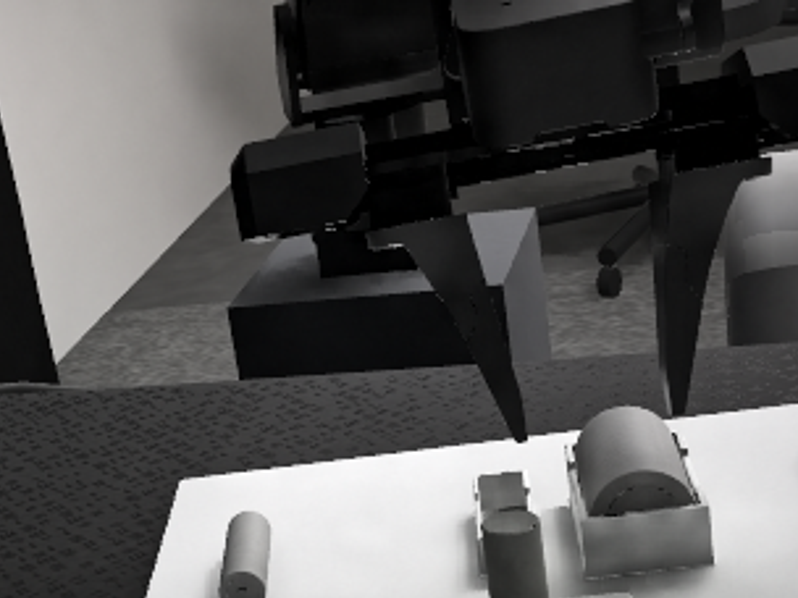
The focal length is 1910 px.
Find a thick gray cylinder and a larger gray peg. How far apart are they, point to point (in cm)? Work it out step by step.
Thick gray cylinder: pixel (636, 460), depth ≈ 58.5 cm
Larger gray peg: pixel (526, 567), depth ≈ 51.4 cm
Gap across the image ≈ 5.4 cm
Depth gap = 58.5 − 51.4 = 7.1 cm
Distance = √(gap across the image² + depth gap²) = √(5.4² + 7.1²) = 8.9 cm
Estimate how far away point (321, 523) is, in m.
0.666
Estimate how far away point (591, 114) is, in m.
0.487
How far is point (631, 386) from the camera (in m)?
0.761
